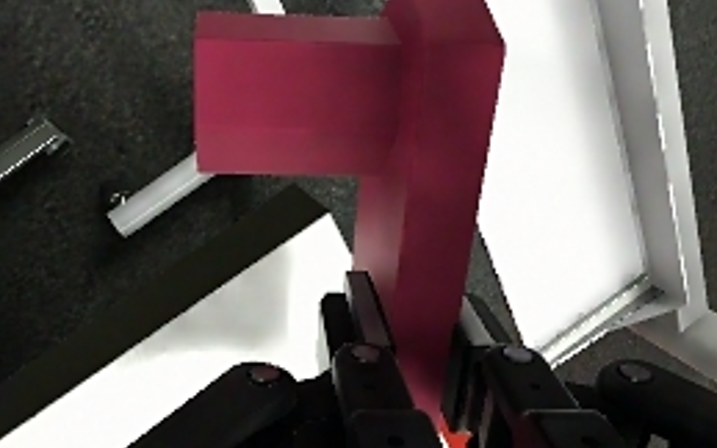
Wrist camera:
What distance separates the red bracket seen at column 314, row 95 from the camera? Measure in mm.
138

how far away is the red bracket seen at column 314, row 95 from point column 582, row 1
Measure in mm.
197

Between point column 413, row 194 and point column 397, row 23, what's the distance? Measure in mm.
37

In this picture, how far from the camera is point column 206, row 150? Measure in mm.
141

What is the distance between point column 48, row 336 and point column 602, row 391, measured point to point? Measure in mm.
969

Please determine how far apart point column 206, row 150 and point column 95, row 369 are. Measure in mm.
93

